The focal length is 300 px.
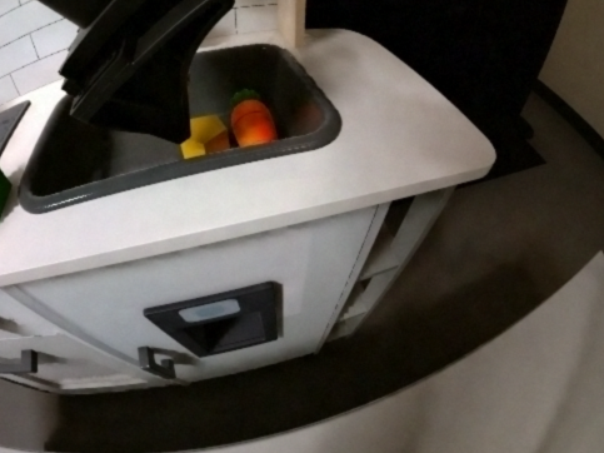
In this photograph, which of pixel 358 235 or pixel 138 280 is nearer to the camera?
pixel 138 280

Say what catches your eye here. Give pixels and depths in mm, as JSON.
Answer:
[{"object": "orange carrot", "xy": [248, 128], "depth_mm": 236}]

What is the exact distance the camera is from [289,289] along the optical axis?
0.871 ft

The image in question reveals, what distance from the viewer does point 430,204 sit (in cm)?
26.8

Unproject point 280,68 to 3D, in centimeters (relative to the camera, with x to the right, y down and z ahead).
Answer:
(-2.0, -15.3, 26.6)

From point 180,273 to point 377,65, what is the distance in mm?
254

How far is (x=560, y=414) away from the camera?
176 mm

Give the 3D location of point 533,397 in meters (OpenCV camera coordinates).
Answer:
(0.213, 0.159, 0.192)

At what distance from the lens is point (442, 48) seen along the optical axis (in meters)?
1.102

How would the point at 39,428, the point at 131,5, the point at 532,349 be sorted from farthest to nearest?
the point at 39,428, the point at 532,349, the point at 131,5

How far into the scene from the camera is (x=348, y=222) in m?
0.203

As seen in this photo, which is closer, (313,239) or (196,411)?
(313,239)

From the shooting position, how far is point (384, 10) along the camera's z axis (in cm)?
97.8

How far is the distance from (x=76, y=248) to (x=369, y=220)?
0.614 ft

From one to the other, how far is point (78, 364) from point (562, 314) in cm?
62.9

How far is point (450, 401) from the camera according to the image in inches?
7.80

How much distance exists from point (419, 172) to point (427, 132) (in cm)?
4.7

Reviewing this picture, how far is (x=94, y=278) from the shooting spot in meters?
0.163
